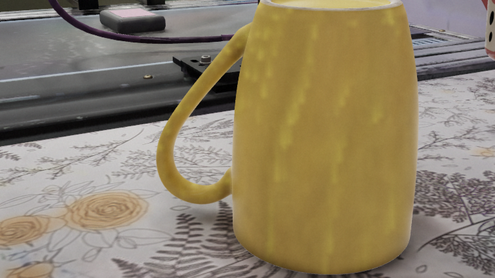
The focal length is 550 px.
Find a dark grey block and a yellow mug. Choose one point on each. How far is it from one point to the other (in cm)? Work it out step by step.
Dark grey block: pixel (139, 15), depth ≈ 70.1 cm
Yellow mug: pixel (327, 92), depth ≈ 19.7 cm
Offset across the image ≈ 21.7 cm
Depth offset = 70.1 - 19.7 = 50.4 cm
Total distance = √(offset across the image² + depth offset²) = √(21.7² + 50.4²) = 54.9 cm
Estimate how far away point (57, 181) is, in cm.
30.2
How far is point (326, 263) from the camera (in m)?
0.218
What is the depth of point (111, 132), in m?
0.373
